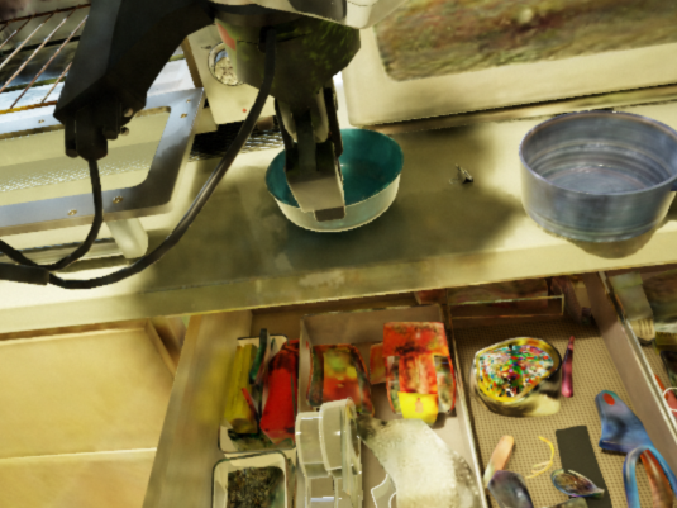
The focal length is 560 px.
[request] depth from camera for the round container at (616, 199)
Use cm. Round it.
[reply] 37 cm
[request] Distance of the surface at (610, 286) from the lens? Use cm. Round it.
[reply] 57 cm
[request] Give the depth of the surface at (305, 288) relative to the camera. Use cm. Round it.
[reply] 45 cm
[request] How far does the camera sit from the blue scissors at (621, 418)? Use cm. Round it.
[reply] 50 cm
